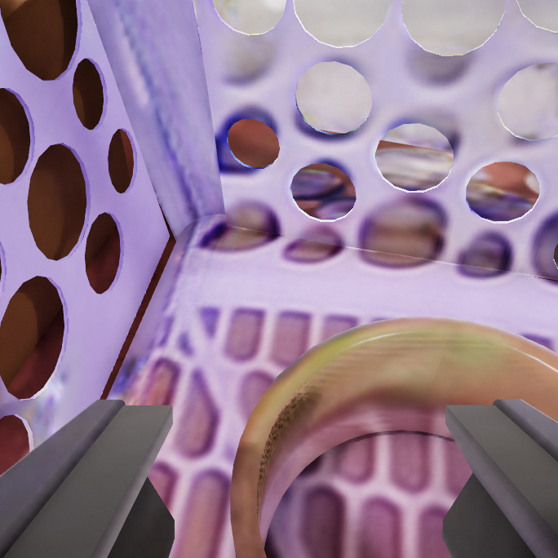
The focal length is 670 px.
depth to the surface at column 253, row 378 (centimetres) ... 20.0
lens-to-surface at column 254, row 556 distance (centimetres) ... 11.8
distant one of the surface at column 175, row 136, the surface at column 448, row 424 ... surface at column 175, row 136
